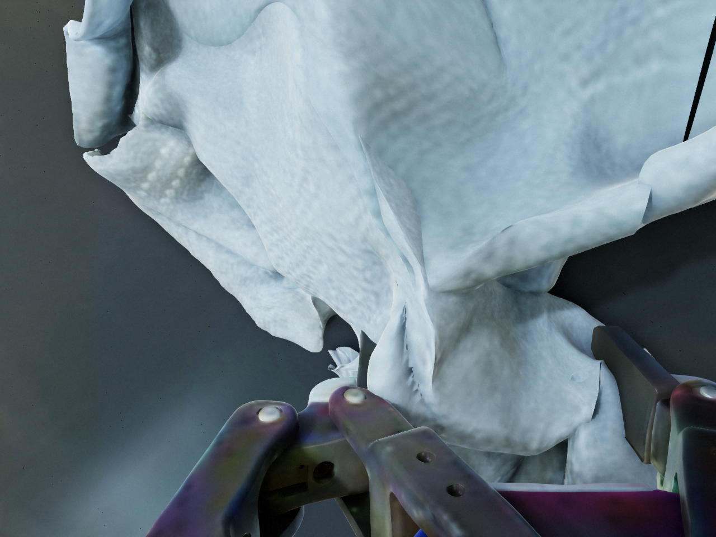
The depth of the spot at (x=655, y=244) is 163 mm.
The estimated distance from the spot at (x=333, y=412) to the spot at (x=10, y=406) is 284 mm.
Measured point to point, the spot at (x=655, y=244) and the spot at (x=580, y=152) are 42 mm apart.
Measured point to point, the spot at (x=545, y=262) and the spot at (x=263, y=498) are 87 mm apart.
Of the spot at (x=263, y=498) and the spot at (x=493, y=29), the camera is closer to the spot at (x=263, y=498).
From where the picture was taken, the spot at (x=10, y=406) is about 310 mm away.
